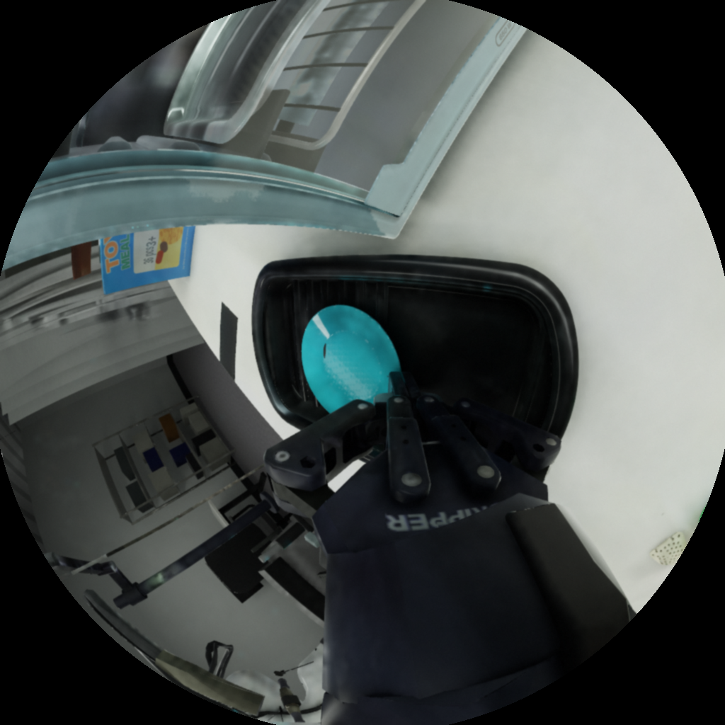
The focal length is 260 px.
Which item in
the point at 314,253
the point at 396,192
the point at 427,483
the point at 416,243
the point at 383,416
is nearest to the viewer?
the point at 427,483

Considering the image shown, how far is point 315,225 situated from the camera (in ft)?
0.255

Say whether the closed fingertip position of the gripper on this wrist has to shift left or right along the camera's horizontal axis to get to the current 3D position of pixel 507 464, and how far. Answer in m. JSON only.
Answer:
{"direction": "right", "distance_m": 0.032}

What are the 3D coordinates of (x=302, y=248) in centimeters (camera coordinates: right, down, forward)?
(-5.1, -9.7, 19.8)

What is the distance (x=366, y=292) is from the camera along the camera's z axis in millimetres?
176

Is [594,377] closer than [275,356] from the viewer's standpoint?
Yes

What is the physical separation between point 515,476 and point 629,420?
0.110 metres

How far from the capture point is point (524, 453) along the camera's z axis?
0.285 ft

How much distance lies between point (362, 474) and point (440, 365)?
10.0 centimetres

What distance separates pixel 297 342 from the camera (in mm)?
231

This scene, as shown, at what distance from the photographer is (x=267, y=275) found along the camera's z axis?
0.192 meters

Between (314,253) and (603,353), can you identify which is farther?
(314,253)

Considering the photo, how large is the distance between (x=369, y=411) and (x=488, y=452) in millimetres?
55

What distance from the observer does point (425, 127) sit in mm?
69

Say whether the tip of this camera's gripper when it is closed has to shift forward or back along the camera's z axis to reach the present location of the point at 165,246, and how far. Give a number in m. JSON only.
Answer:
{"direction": "forward", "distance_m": 0.114}

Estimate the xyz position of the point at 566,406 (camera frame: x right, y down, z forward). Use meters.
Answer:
(0.100, 0.022, 0.097)

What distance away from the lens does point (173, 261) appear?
1.035 feet

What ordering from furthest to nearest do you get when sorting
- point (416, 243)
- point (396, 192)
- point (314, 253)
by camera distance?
point (314, 253) > point (416, 243) > point (396, 192)

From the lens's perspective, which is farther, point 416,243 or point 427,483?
point 416,243

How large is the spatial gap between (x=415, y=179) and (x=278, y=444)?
12.6 centimetres

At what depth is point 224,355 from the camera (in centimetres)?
35.1

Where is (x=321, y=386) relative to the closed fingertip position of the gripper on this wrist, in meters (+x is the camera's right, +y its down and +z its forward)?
(-0.061, 0.007, 0.052)

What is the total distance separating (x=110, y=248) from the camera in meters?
0.210

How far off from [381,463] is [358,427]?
1.30 inches

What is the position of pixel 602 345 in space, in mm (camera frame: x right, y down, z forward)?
(133, -9, 98)

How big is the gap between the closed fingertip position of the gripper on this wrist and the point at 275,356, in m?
0.126

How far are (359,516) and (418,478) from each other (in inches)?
0.82
